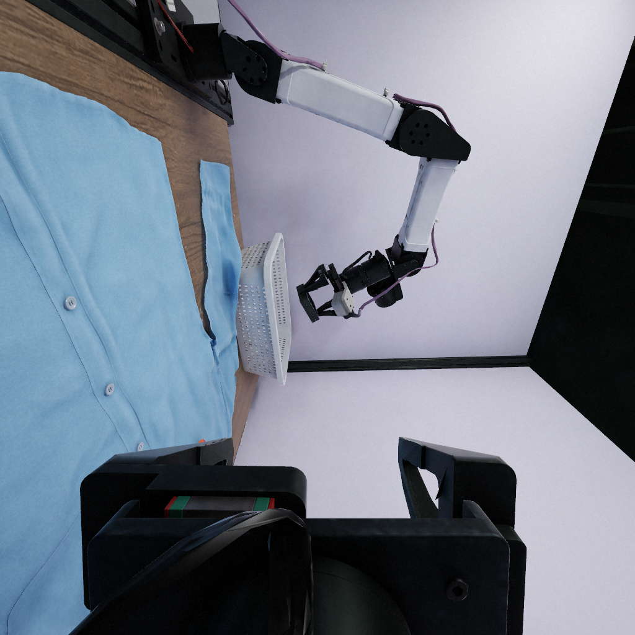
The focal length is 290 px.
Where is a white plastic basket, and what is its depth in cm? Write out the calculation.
Position in the image: (264, 252)
Endpoints: (256, 244), (268, 377)
Span in pixels = √((268 − 256)² + (377 − 244)²) = 134 px
Real span ≈ 33.6 cm
Depth = focal length × real span / span in pixels = 290 × 33.6 / 134 = 72.7 cm
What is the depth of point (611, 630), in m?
0.438
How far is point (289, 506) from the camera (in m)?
0.084
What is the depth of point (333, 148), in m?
0.758
